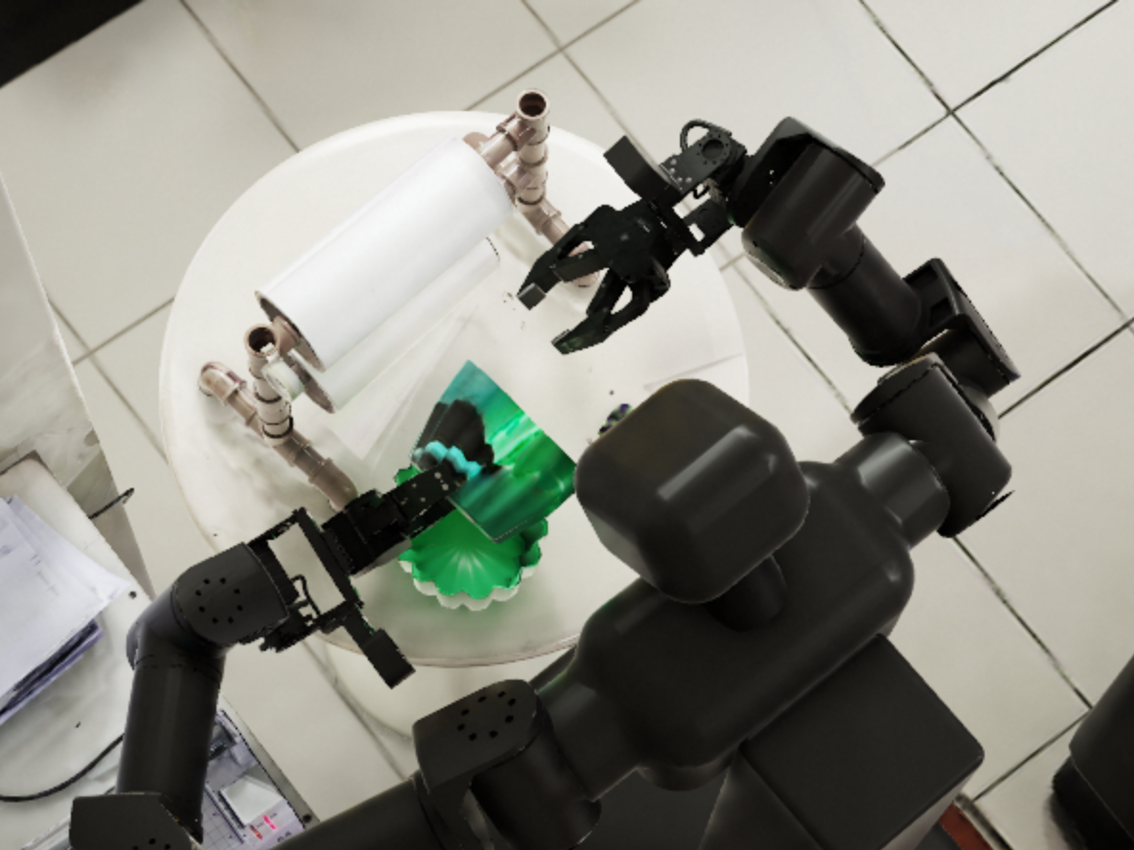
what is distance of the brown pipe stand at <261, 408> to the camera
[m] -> 2.67
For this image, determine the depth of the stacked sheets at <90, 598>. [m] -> 2.58
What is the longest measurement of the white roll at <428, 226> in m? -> 0.24
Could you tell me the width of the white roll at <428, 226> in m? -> 0.10
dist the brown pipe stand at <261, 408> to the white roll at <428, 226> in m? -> 0.25
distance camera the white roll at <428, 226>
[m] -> 2.59
